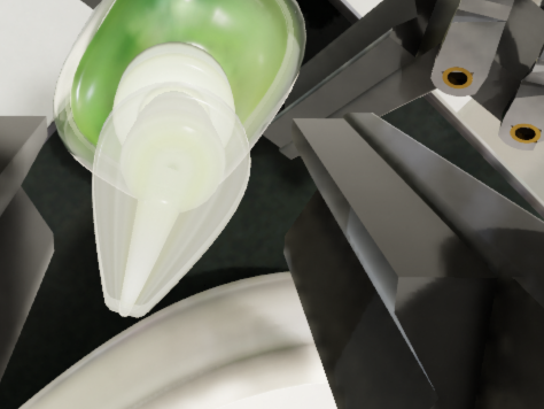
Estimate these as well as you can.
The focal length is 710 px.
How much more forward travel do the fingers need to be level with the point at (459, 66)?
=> 0.042 m or so.
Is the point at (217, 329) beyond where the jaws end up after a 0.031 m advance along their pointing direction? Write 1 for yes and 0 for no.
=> 1
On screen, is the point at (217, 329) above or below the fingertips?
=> In the image, the point at (217, 329) is below the fingertips.
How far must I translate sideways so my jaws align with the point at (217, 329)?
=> I'd say 0.011 m right.
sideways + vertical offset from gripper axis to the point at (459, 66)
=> Approximately 0.058 m right and 0.012 m up.
